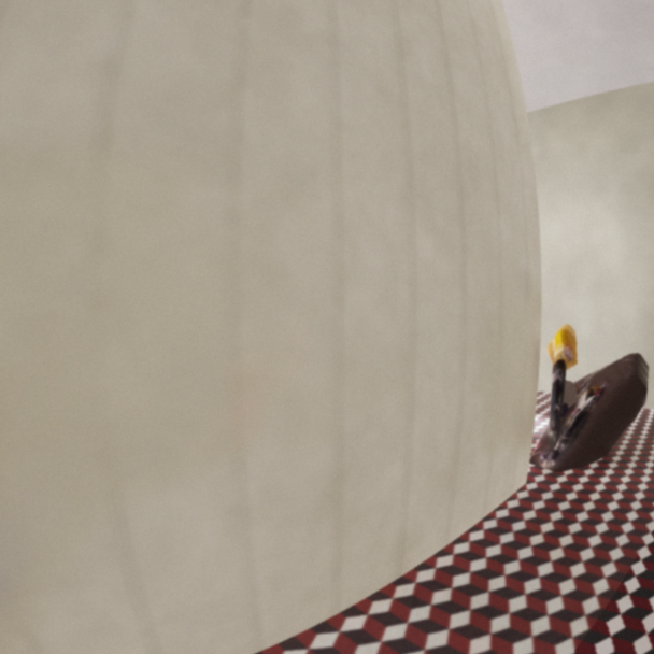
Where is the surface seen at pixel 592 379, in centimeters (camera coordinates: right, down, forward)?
(144.4, 28.0, 184.9)

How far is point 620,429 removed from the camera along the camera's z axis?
5.691 feet

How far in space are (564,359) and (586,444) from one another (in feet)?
1.51

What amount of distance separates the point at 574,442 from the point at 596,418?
0.541ft

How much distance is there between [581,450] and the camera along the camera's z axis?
1.69 metres

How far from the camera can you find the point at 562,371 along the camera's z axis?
5.767ft

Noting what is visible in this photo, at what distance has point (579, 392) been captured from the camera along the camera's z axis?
193.2 cm

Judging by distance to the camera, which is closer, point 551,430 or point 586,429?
point 586,429

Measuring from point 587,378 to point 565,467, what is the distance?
53.6 centimetres

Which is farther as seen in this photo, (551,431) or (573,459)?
(551,431)

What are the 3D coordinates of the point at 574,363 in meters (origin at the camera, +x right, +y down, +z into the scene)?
(1.226, 0.175, 1.724)

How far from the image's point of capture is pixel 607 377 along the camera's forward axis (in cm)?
175.1

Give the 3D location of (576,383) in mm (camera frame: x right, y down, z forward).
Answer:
(1431, 320, 1991)

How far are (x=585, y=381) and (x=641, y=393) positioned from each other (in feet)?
1.12

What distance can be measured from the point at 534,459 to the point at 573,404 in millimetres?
373

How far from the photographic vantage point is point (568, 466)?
1.70 meters

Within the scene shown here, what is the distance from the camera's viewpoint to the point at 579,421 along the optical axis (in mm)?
1764

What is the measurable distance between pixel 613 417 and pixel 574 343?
1.583 ft

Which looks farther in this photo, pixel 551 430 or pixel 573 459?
pixel 551 430

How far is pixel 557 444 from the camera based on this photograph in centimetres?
178.8

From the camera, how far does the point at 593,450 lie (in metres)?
1.71
